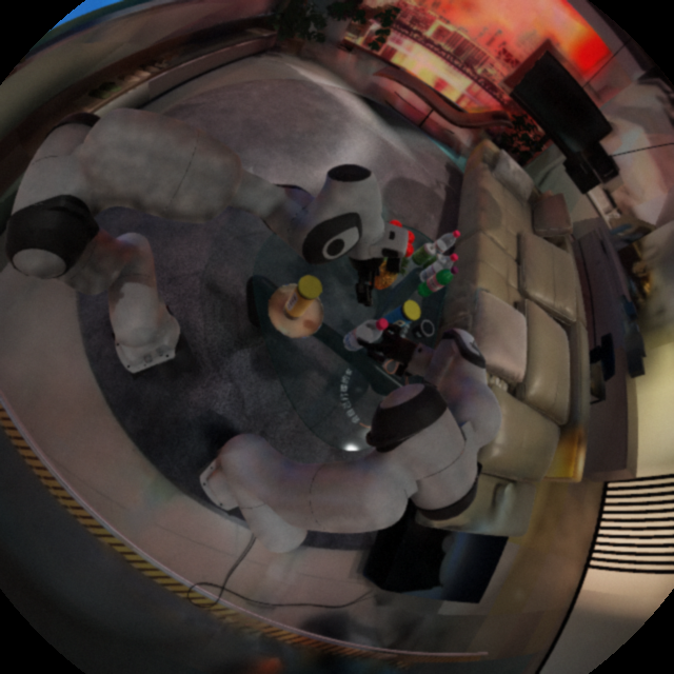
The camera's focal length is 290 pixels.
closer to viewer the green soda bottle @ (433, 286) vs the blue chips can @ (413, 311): the blue chips can
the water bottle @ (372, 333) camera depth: 816mm
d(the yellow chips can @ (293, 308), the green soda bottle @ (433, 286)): 608mm
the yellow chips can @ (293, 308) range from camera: 886mm
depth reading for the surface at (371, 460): 350mm
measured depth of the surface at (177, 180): 220mm
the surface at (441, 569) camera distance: 1040mm
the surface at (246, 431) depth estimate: 1165mm
